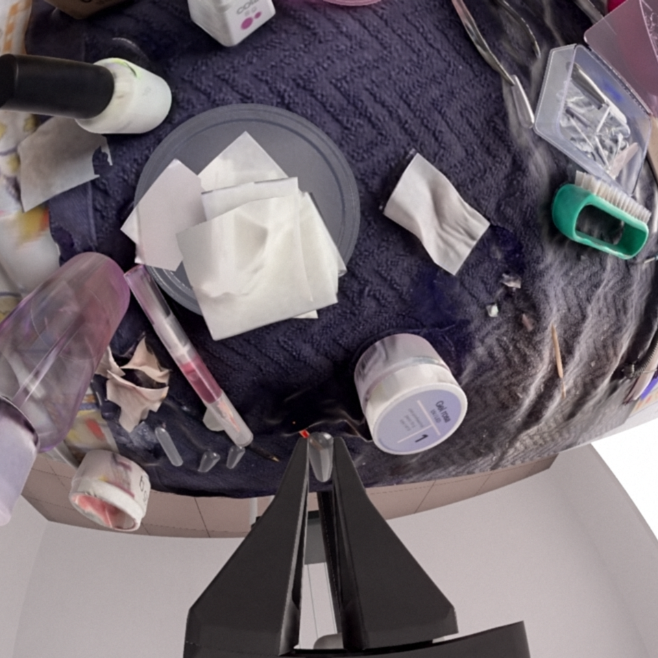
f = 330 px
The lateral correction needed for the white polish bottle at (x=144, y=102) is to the left.
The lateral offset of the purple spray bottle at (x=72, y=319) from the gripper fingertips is 9 cm left.
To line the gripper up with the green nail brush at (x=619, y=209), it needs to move 18 cm right.
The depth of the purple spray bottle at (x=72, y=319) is 9 cm.
